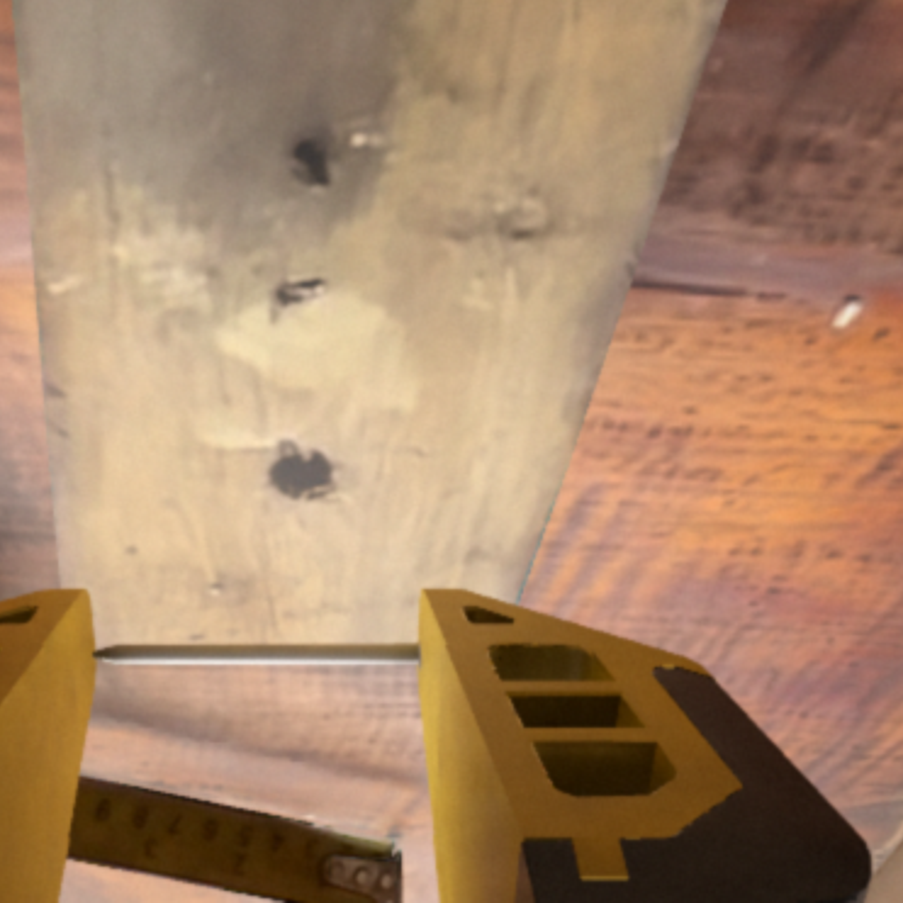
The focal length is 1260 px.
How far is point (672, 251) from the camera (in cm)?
23.5
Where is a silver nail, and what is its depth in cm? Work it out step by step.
Pixel: (139, 655)
Opposite edges: (93, 655), (420, 655)
Size in the image = 420 - 93 = 327 px
Actual size ≈ 4.1 cm
Depth = focal length · actual size / size in the image = 1260 · 4.1 / 327 = 15.8 cm
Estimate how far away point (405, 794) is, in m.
0.37
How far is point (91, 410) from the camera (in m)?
0.18
